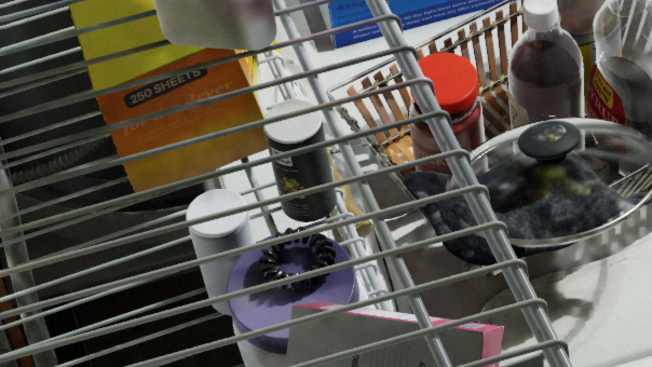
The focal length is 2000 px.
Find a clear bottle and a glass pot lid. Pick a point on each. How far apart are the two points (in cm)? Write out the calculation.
Clear bottle: pixel (541, 91), depth ~ 178.4 cm
Glass pot lid: pixel (539, 203), depth ~ 168.0 cm
Gap across the image ~ 9.9 cm
Depth gap = 178.4 - 168.0 = 10.4 cm
Distance = sqrt(gap across the image**2 + depth gap**2) = sqrt(9.9**2 + 10.4**2) = 14.4 cm
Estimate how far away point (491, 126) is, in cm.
191.6
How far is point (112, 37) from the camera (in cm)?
141.5
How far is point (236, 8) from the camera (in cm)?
101.2
